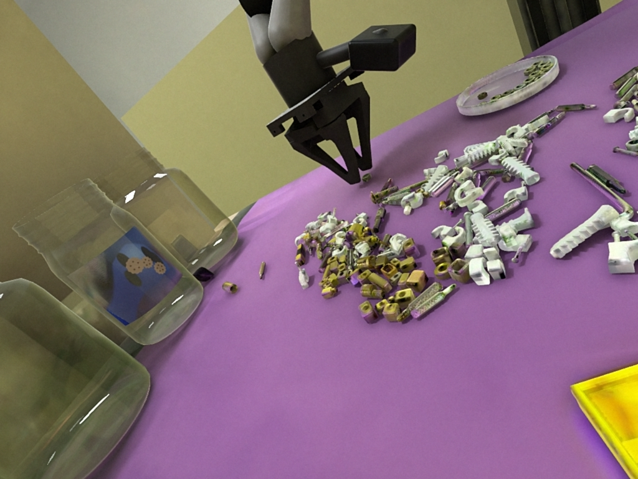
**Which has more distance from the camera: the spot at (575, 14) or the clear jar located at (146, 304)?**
The spot at (575, 14).

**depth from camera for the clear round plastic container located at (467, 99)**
374 millimetres.

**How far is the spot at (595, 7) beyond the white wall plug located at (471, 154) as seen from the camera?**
271 millimetres.

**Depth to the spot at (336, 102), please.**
308 millimetres.

